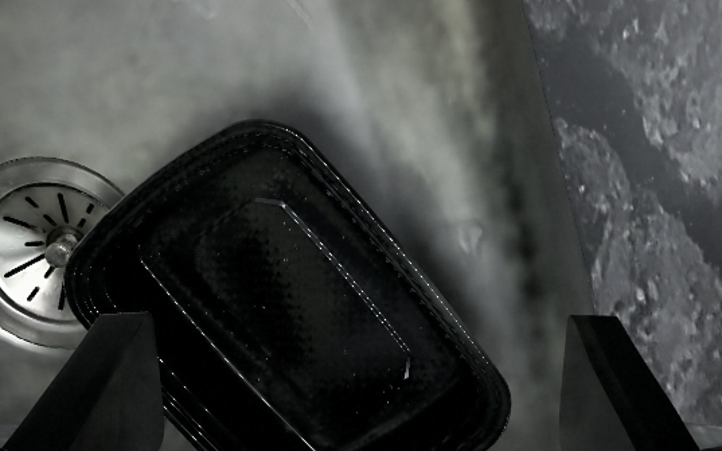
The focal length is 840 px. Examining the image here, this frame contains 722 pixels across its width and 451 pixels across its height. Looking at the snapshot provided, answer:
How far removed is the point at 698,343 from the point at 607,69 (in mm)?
112

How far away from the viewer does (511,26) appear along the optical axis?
34.2 cm

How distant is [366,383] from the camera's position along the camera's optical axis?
1.587 feet

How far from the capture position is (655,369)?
32.1 cm

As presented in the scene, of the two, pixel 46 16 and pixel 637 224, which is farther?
pixel 46 16

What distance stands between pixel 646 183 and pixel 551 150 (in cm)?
4.4

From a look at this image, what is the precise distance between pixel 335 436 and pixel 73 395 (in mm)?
415

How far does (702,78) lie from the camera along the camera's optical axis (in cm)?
28.4

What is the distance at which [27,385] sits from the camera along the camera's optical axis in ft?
1.64

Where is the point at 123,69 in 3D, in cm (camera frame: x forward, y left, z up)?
(43.7, 12.3, 8.1)

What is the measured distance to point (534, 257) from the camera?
1.468 ft

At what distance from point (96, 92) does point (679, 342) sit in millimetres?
310

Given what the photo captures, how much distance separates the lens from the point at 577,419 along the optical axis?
113 millimetres

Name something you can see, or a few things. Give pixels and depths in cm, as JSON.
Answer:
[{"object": "black plastic container", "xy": [225, 256], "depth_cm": 46.4}]

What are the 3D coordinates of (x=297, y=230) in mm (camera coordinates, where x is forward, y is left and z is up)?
(456, 34, -3)

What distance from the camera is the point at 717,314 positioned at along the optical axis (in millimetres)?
312

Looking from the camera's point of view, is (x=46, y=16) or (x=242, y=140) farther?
(x=46, y=16)

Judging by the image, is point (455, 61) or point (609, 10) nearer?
point (609, 10)
